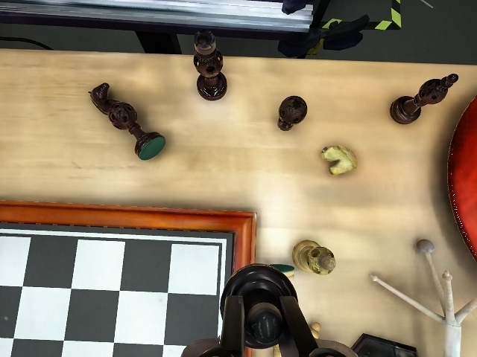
Input: Say whether I should move up or down, in my camera's view, to point at the white branched stick seen at (x=449, y=329). Answer in a sentence.
Output: The gripper, to aim squarely at the white branched stick seen at (x=449, y=329), must move in the image down.
Input: How far across, left or right, is the white branched stick seen at (x=449, y=329) from the jaws? [cm] No need to be exact. Answer in a sentence.
Output: The horizontal offset in the image from the tool tip to the white branched stick seen at (x=449, y=329) is 15 centimetres right.
Input: How far forward until the jaws are level with the white branched stick seen at (x=449, y=329)? [cm] No need to be exact. Answer in a sentence.
Output: The forward distance from the fingertips along the gripper's axis to the white branched stick seen at (x=449, y=329) is 9 centimetres.
